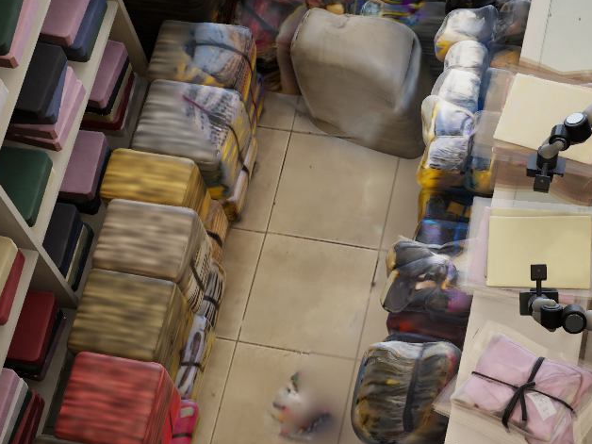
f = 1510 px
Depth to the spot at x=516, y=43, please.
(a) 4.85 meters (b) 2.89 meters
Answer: (a)
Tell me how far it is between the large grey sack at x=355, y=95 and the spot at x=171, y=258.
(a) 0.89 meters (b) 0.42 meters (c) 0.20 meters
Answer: (a)
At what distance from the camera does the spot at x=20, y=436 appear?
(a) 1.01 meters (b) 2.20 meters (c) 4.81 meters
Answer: (c)
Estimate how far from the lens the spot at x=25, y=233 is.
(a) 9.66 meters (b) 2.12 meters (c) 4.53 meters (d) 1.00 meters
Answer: (c)
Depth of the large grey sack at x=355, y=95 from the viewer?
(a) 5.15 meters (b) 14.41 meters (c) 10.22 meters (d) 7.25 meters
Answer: (a)
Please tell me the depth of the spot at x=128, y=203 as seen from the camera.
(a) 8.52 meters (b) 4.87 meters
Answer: (b)
